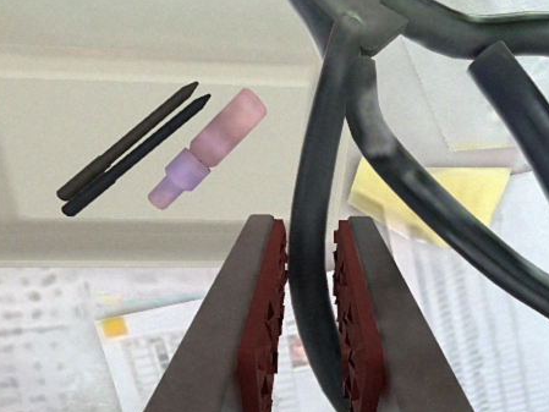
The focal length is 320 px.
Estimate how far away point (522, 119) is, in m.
0.080
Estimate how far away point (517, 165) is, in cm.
28.4
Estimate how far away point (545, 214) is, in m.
0.285
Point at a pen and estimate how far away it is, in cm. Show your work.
Pixel: (89, 175)
Edges: (59, 198), (198, 83)
Size in the image = sqrt((198 - 59)**2 + (198 - 83)**2) = 180 px
True size ~ 14.1 cm
Distance = focal length * true size / size in the image = 320 * 14.1 / 180 = 25.1 cm
